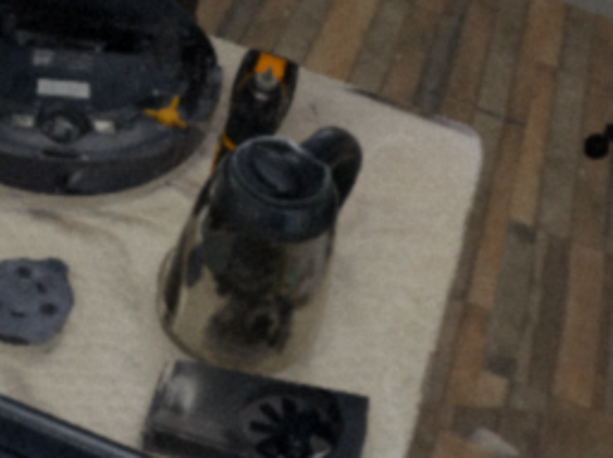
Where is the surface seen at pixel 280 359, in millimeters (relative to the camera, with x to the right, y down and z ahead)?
(-23, 115, 954)

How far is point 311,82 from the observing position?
129.1 centimetres

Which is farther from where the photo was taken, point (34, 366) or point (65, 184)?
point (65, 184)

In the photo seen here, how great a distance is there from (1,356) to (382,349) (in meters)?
0.354

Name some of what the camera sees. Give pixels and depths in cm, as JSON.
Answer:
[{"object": "black robot vacuum", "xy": [46, 70], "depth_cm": 109.4}, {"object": "electric kettle", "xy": [254, 203], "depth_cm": 86.4}, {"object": "black graphics card", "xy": [196, 418], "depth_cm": 88.0}]

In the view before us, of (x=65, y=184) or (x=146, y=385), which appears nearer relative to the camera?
(x=146, y=385)

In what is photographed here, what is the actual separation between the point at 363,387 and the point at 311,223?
7.74 inches

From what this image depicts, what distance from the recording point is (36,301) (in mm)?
947

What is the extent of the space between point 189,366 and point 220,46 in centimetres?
50.7

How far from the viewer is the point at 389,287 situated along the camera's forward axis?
1.089m

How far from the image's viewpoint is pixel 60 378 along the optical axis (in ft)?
3.015

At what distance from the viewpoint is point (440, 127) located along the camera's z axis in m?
1.289

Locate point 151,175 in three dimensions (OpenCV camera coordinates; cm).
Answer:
(-15.6, -5.4, 108.7)

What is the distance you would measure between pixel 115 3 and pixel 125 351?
43.4 cm

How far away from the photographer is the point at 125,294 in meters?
0.998

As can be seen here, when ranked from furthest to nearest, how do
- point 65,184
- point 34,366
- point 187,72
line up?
point 187,72
point 65,184
point 34,366

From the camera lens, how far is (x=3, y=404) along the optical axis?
82.5 centimetres

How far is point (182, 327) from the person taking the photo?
948 millimetres
